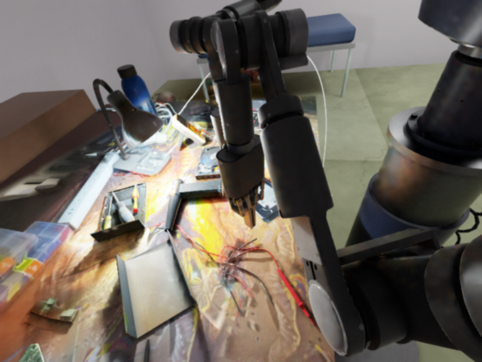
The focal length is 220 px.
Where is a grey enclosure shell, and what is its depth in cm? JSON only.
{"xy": [144, 275], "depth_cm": 48.3}
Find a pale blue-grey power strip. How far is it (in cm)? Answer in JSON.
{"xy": [74, 208], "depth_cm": 61.8}
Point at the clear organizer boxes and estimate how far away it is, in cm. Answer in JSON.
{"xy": [14, 278], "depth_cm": 48.2}
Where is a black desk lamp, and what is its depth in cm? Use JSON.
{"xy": [139, 133], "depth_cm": 57.9}
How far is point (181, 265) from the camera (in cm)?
45.6
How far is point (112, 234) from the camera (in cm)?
55.9
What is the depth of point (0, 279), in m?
0.482
